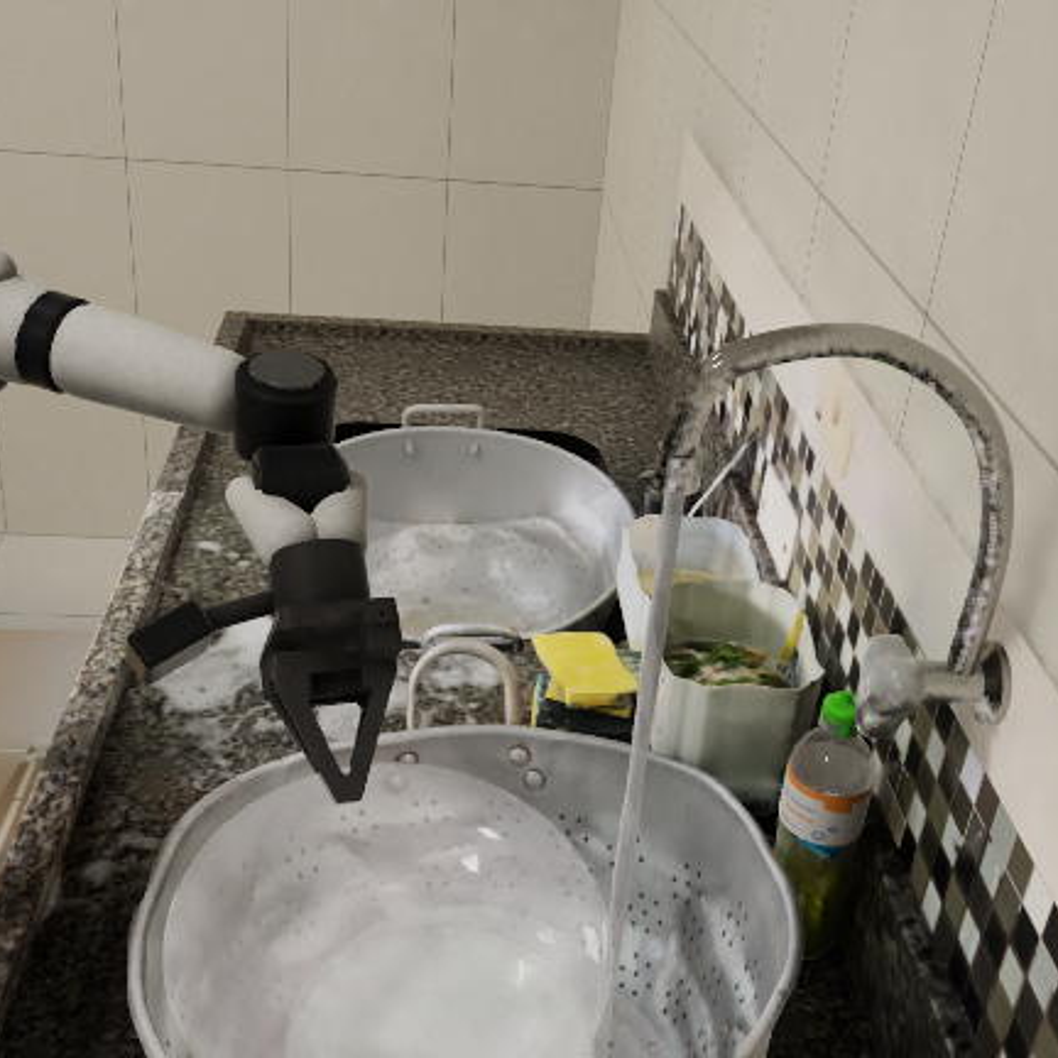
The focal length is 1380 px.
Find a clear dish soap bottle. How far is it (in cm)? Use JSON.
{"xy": [816, 767], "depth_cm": 94.7}
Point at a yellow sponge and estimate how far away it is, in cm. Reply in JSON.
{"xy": [589, 679], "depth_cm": 121.8}
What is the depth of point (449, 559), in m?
1.780
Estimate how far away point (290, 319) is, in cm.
201.9
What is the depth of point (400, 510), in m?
1.746
